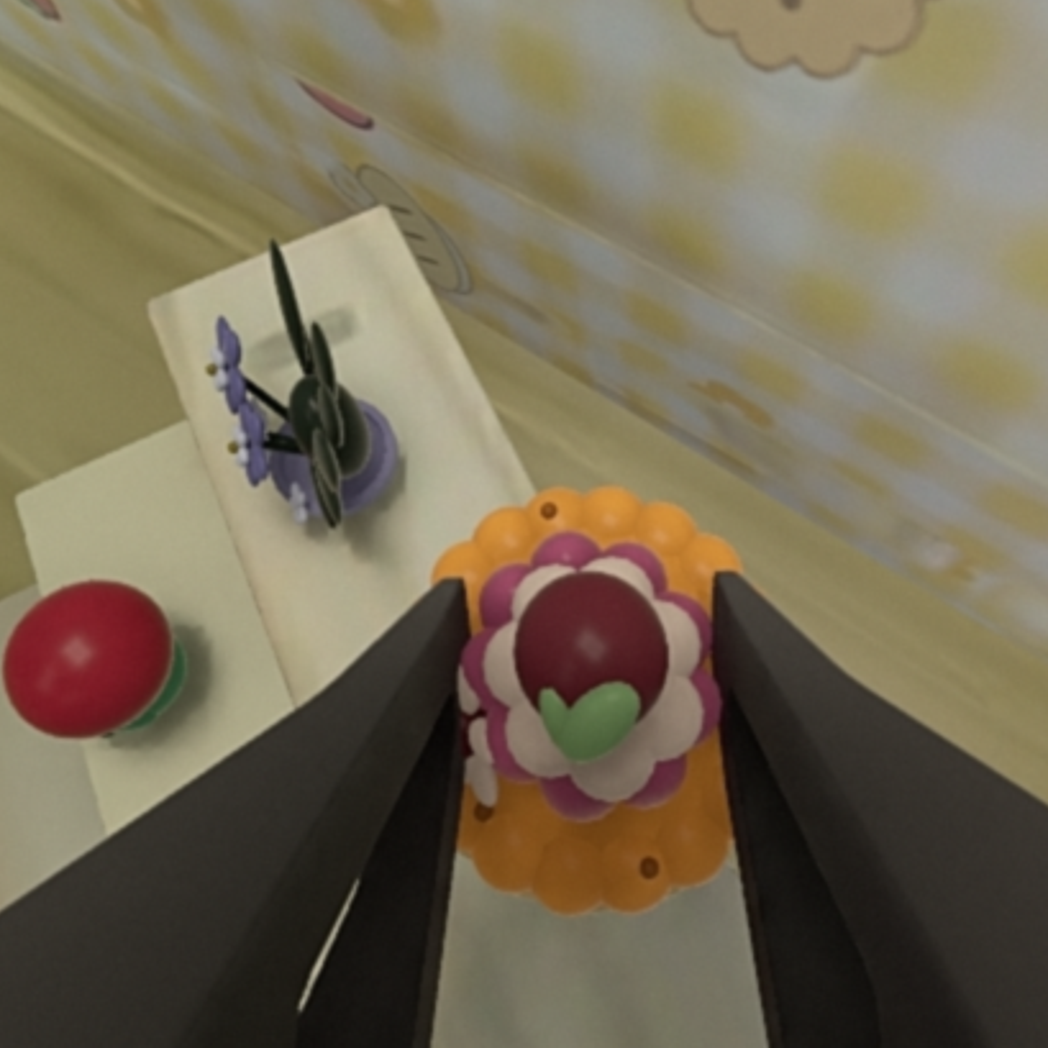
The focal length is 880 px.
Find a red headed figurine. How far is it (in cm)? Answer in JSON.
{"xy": [121, 675], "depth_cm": 19.4}
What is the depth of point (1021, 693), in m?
0.340
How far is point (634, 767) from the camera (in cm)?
9.1
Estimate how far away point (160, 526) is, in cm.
25.4
